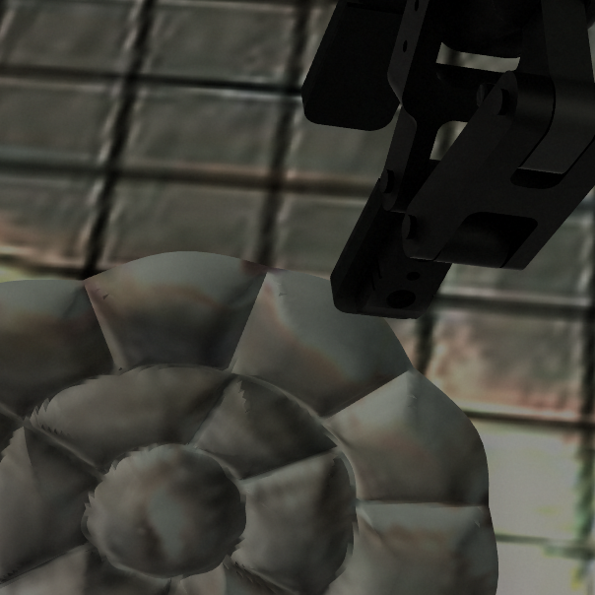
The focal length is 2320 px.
Q1. Which has more distance from the camera: the spot at pixel (416, 246) or the spot at pixel (436, 489)?
(A) the spot at pixel (416, 246) (B) the spot at pixel (436, 489)
A1. B

Q2. Which lies at the greater depth: the spot at pixel (425, 94) or the spot at pixel (459, 435)?
(A) the spot at pixel (459, 435) (B) the spot at pixel (425, 94)
A2. A

Q3. In this photo, does the spot at pixel (528, 486) lie less than 80 centimetres from the point the shot was taken from?
(A) No (B) Yes
A3. B

Q4. camera to the spot at pixel (249, 103) longer than camera to the spot at pixel (123, 588)?
(A) Yes (B) No
A4. A

